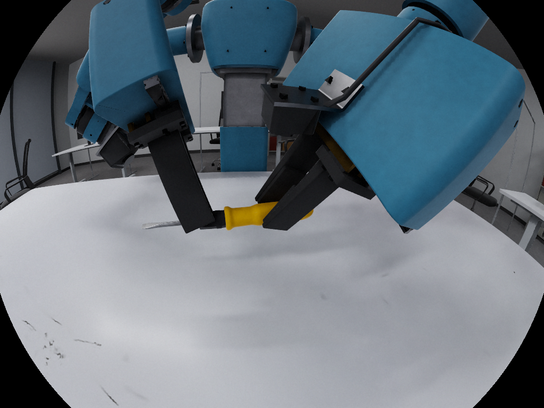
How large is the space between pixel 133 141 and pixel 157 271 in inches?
5.89

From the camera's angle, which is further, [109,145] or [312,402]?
[109,145]

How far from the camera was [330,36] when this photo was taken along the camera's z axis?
0.10 metres

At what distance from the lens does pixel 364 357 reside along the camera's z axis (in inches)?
4.25

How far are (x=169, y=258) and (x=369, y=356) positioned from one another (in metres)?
0.23

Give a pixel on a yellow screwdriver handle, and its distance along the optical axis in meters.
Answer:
(252, 214), 0.150 meters

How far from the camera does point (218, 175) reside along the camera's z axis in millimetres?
502

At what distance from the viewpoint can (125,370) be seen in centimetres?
7.9

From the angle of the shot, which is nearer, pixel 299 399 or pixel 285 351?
pixel 299 399

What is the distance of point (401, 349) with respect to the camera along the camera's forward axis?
0.11 meters

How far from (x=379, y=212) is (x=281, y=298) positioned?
10.60 inches

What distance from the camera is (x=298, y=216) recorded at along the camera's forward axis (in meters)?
0.14

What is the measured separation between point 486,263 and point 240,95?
682 millimetres

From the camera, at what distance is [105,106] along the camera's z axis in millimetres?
62

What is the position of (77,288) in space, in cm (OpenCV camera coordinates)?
(-22.0, 9.5, 13.0)

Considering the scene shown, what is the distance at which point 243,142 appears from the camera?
0.55 m

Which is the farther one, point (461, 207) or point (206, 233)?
point (461, 207)

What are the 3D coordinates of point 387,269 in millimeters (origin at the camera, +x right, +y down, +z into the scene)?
(139, 78, 201)
